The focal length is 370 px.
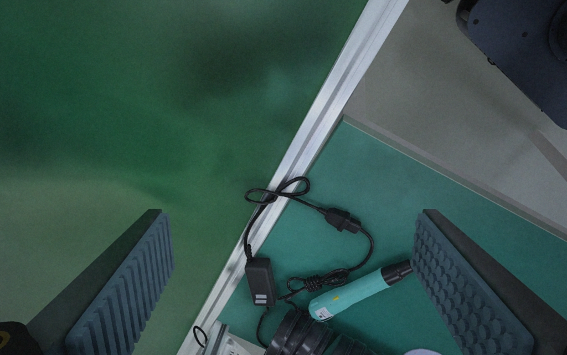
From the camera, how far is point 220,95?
0.547 m

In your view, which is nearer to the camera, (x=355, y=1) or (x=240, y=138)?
(x=355, y=1)

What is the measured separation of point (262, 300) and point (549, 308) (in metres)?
0.676

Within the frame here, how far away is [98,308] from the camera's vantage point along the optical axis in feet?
0.262

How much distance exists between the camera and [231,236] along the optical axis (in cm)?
69.3

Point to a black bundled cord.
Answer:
(309, 282)

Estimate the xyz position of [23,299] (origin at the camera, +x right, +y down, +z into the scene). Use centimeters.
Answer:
(-66.7, 31.3, 93.8)

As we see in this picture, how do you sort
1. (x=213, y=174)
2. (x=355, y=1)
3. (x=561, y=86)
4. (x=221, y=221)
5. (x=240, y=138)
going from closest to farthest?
(x=355, y=1) → (x=240, y=138) → (x=213, y=174) → (x=221, y=221) → (x=561, y=86)

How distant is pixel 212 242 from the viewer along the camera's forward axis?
711 millimetres

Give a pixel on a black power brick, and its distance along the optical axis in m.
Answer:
[259,290], 0.700 m

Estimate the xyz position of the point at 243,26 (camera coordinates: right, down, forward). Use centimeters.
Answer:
(-5.3, -20.2, 48.9)

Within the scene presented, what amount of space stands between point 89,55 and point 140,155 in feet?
0.562

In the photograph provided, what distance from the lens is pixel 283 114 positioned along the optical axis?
54.5 centimetres

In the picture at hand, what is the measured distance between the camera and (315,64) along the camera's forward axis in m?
0.498

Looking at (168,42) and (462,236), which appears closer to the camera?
(462,236)

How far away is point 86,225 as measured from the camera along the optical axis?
74.9cm

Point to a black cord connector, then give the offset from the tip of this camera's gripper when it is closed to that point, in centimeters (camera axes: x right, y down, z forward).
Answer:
(335, 219), offset (8.2, 5.0, 45.2)

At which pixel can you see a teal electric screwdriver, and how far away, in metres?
(379, 278), 0.635 metres

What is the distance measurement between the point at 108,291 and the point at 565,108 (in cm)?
122.1

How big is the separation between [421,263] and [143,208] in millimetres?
654

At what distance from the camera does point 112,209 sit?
712mm
